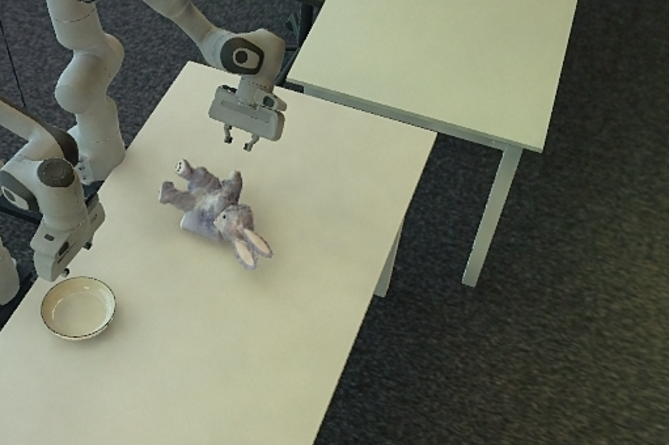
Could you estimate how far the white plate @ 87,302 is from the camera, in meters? 2.28
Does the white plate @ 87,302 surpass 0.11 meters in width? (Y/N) Y
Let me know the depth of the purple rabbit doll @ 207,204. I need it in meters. 2.38
